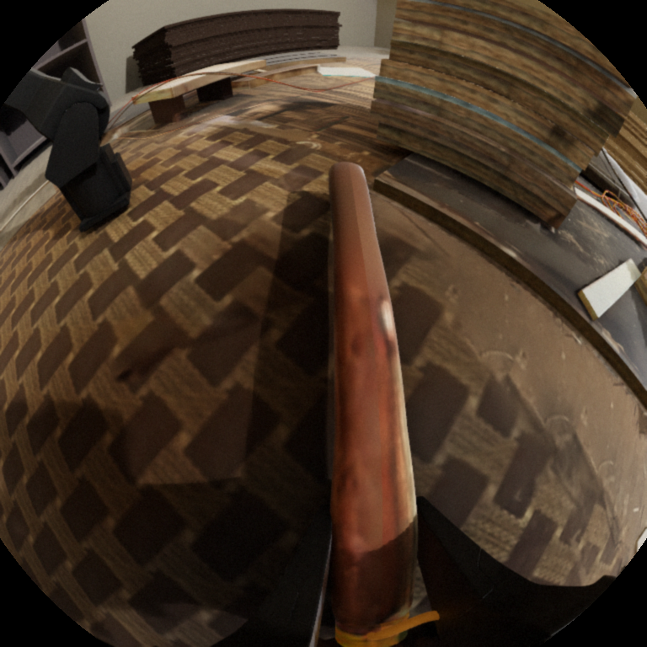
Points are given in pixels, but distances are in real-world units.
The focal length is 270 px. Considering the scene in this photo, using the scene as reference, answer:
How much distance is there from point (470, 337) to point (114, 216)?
0.342 m

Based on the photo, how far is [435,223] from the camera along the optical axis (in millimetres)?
195

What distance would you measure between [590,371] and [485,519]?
14.5 cm

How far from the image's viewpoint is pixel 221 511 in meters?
0.101

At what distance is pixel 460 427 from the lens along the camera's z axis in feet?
0.400

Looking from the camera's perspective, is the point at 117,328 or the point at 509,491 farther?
the point at 117,328

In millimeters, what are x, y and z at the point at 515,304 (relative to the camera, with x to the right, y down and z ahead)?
(140, -14, 160)

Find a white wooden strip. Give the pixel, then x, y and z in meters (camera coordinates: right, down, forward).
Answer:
(620, 280), at (0.317, -0.045, 0.155)

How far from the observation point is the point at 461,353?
0.142m

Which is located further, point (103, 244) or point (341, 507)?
point (103, 244)

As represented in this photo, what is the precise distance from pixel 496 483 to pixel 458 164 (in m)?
0.265

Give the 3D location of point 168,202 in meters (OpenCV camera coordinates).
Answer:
(-0.150, -0.117, 0.210)

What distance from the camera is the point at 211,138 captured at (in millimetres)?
283

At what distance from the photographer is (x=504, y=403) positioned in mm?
127

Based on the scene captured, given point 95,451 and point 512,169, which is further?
point 512,169

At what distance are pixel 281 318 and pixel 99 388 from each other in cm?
13.0

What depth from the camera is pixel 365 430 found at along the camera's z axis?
83mm

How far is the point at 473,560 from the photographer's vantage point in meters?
0.045
